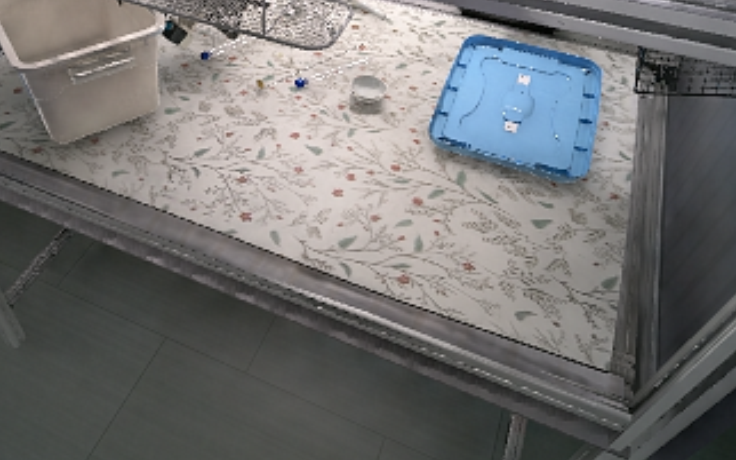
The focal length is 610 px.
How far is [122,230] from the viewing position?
0.86 meters

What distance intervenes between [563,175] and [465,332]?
0.34m

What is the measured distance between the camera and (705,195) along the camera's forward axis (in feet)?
2.99

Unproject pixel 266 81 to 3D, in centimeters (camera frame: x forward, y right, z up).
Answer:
(108.0, -19.1, 27.3)

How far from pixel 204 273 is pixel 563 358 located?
1.604ft

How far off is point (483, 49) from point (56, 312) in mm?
1252

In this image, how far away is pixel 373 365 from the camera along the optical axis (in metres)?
1.60

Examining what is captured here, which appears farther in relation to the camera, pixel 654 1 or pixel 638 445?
pixel 638 445

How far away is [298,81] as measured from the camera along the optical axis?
106.3 centimetres

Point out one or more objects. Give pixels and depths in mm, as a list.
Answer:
- blue plastic box lid [520, 115]: 1079 mm

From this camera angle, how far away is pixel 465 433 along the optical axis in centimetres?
153.0

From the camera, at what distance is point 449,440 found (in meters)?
1.51

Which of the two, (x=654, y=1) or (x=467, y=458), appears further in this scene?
(x=467, y=458)

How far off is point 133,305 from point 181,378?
262mm

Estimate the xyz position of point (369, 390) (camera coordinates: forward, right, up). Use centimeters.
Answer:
(155.7, -1.4, -39.1)

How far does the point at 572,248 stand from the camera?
3.005 feet

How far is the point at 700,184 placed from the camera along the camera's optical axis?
37.17 inches

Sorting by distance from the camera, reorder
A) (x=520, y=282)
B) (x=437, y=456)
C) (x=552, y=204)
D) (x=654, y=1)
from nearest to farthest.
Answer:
(x=654, y=1) < (x=520, y=282) < (x=552, y=204) < (x=437, y=456)
